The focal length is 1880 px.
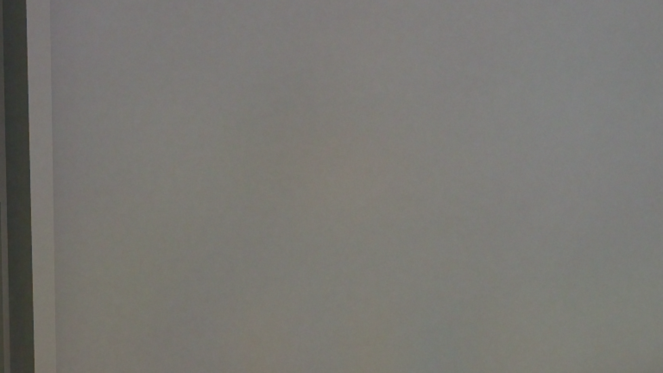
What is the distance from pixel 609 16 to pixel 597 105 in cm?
8.5

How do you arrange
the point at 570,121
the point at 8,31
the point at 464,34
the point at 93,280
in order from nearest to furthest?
the point at 8,31 → the point at 93,280 → the point at 464,34 → the point at 570,121

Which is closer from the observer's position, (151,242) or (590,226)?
(151,242)

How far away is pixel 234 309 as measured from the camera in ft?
5.114

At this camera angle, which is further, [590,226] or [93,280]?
[590,226]

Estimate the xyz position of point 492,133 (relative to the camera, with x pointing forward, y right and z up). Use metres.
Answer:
(1.638, 0.141, 0.046)

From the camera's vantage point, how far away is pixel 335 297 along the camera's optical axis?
1614 millimetres

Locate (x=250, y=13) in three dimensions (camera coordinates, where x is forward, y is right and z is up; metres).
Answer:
(1.452, -0.062, 0.134)

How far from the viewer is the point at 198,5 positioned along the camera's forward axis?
1423 mm

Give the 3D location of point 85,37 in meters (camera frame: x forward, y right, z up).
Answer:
(1.381, -0.181, 0.110)

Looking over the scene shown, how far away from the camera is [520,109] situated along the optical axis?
64.78 inches

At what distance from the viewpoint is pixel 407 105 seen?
5.164 ft

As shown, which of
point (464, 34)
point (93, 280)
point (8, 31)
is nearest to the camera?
point (8, 31)

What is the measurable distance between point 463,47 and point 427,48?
0.037 meters

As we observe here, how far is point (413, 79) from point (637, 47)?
24.7 centimetres

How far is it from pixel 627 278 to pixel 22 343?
0.633 metres

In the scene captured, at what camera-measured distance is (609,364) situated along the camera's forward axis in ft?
6.048

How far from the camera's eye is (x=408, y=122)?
1.582 metres

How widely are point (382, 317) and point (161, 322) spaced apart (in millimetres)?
226

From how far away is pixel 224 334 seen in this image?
1.563 m

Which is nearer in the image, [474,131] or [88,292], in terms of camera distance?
[88,292]

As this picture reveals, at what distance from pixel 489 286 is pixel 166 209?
0.365 m

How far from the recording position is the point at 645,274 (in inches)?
71.65
